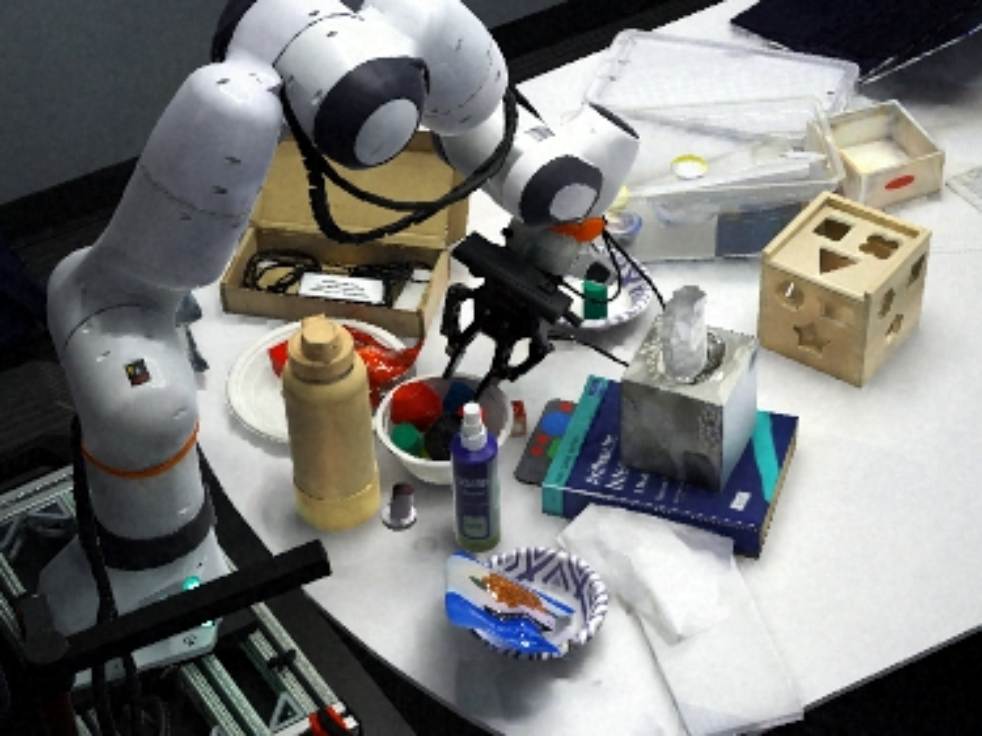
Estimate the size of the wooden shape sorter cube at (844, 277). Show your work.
True size ≈ 19.7 cm
Endpoints: (811, 366), (871, 206)
Size in the image = sqrt((871 - 811)^2 + (366 - 206)^2) = 171 px
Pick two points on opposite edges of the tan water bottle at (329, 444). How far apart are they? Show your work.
True size ≈ 8.9 cm
Endpoints: (291, 449), (373, 439)
Size in the image = sqrt((373 - 291)^2 + (449 - 439)^2) = 83 px
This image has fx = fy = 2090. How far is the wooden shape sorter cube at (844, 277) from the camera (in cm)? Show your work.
Distance = focal length * true size / size in the image = 2090 * 19.7 / 171 = 240.8 cm
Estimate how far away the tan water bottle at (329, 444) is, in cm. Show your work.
Distance = focal length * true size / size in the image = 2090 * 8.9 / 83 = 224.1 cm
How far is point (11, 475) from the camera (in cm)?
236.9
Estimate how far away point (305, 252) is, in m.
2.64
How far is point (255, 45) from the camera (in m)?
1.83
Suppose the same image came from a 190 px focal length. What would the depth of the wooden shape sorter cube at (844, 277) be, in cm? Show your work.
Distance = focal length * true size / size in the image = 190 * 19.7 / 171 = 21.9 cm
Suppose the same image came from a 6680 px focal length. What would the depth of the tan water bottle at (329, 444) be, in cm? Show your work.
Distance = focal length * true size / size in the image = 6680 * 8.9 / 83 = 716.3 cm
